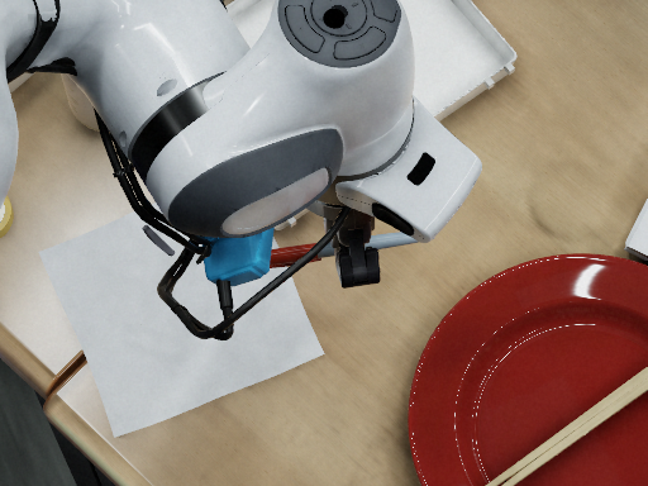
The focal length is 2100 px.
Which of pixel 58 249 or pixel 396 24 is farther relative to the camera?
pixel 58 249

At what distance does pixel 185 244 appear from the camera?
1278mm

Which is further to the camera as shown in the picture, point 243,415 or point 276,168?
point 243,415

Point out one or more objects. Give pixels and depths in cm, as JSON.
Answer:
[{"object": "wooden chopsticks", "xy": [594, 418], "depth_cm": 150.7}]

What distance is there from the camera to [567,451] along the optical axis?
152.0 centimetres

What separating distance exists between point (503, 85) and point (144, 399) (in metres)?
0.372

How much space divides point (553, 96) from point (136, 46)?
507 millimetres

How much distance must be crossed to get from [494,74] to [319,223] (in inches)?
6.96

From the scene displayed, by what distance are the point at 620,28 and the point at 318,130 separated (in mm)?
519

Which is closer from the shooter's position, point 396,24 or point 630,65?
point 396,24

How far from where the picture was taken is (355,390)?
1544mm

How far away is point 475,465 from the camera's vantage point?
1516 millimetres

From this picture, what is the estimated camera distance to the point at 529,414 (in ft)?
5.023

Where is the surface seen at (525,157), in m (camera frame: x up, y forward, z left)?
(0.066, 1.612, -0.155)

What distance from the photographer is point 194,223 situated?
3.975 ft

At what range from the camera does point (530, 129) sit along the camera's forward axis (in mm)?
1620

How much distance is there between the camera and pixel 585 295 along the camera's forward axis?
5.091 ft

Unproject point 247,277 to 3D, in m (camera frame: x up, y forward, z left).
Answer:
(-0.022, 1.321, 0.048)
